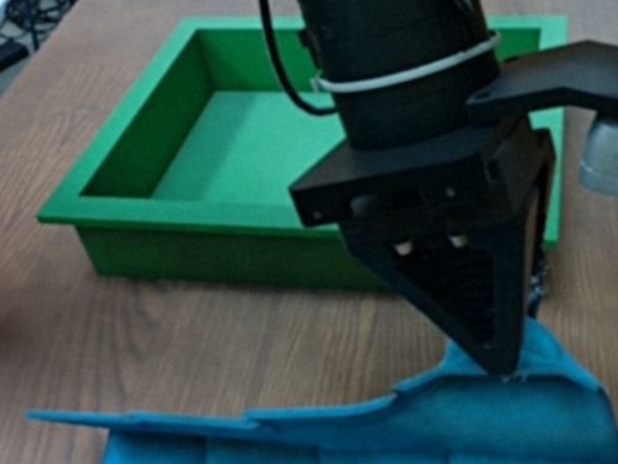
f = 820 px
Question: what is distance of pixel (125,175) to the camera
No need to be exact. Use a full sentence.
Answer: The camera's distance to pixel (125,175) comes out to 68cm.

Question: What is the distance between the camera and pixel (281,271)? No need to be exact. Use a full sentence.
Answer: The range from the camera to pixel (281,271) is 61cm.

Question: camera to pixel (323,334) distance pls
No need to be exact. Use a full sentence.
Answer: Pixel (323,334) is at a depth of 58cm.

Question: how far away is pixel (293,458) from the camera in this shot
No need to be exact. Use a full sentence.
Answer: Along the camera's viewing axis, pixel (293,458) is 45cm out.

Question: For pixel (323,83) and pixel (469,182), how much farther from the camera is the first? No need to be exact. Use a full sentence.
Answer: The front-to-back separation from pixel (469,182) back to pixel (323,83) is 4cm.

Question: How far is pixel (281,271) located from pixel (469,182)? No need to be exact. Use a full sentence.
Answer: The estimated distance from pixel (469,182) to pixel (281,271) is 39cm.

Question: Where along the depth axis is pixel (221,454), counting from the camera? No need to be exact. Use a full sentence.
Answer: Along the camera's viewing axis, pixel (221,454) is 47cm out.

